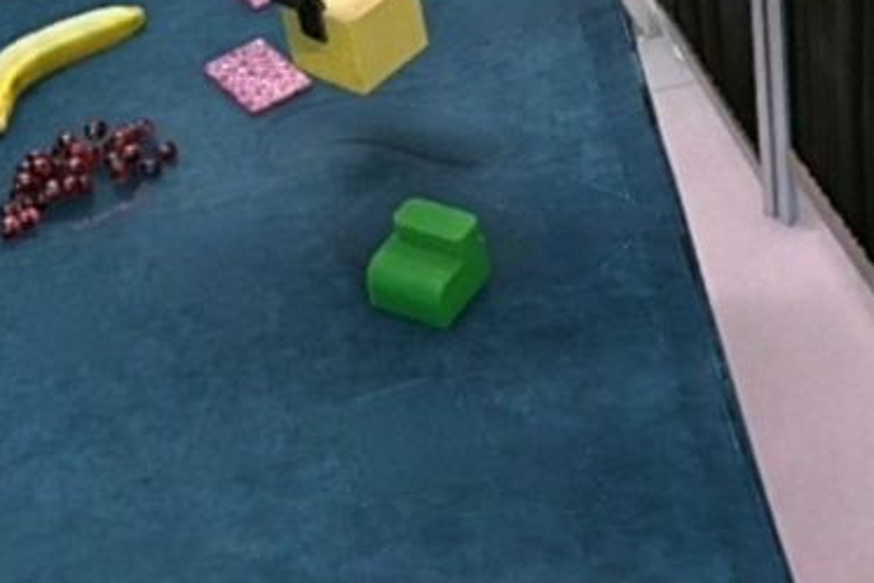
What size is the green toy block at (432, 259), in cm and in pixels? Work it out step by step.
Real span: about 8.2 cm
Opposite edges: (413, 318), (449, 208)
Span in pixels = sqrt((449 - 413)^2 + (318 - 208)^2) = 116 px
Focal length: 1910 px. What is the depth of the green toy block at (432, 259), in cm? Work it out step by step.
Distance = focal length * real span / span in pixels = 1910 * 8.2 / 116 = 135.0 cm
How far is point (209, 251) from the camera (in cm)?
145.7
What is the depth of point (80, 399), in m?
1.36
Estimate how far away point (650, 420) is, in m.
1.24
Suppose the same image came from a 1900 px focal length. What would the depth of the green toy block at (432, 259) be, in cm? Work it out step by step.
Distance = focal length * real span / span in pixels = 1900 * 8.2 / 116 = 134.3 cm
